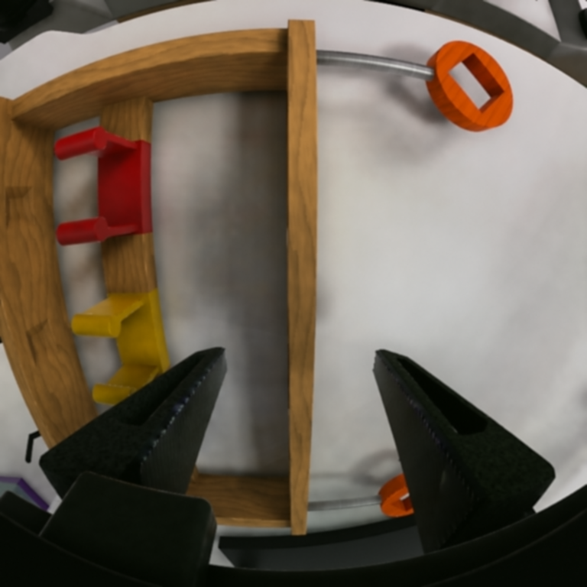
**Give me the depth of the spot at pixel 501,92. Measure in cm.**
7.6 centimetres or so.

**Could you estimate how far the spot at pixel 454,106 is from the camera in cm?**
The camera is 7.7 centimetres from the spot at pixel 454,106.

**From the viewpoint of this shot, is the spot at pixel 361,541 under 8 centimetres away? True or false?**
false

